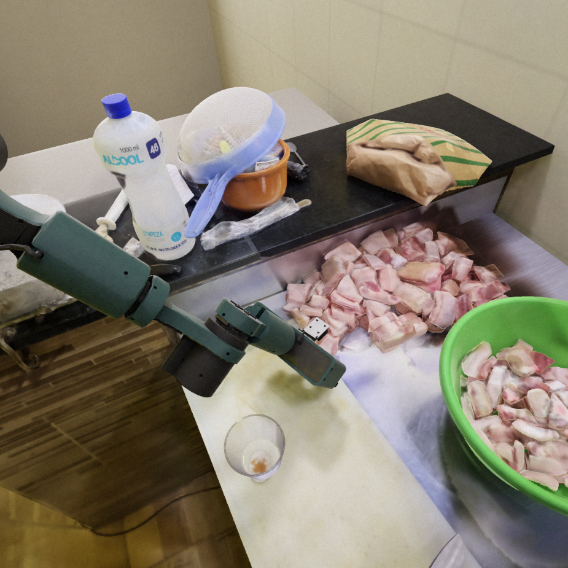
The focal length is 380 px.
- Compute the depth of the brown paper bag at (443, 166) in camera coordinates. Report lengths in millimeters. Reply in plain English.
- Roughly 663 millimeters from the viewpoint.
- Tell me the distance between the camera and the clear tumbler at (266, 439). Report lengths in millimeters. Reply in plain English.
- About 604 millimeters.
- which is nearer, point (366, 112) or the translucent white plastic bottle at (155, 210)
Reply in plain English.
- Looks like the translucent white plastic bottle at (155, 210).
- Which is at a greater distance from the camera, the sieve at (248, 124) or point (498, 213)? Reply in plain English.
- That would be point (498, 213).
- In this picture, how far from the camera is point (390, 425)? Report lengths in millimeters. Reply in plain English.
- Its depth is about 623 millimeters.
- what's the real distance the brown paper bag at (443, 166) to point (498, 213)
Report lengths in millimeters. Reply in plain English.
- About 426 millimeters, straight-line.
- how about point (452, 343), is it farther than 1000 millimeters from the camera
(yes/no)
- no
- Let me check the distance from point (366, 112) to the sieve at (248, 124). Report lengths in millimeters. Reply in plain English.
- Just about 926 millimeters.
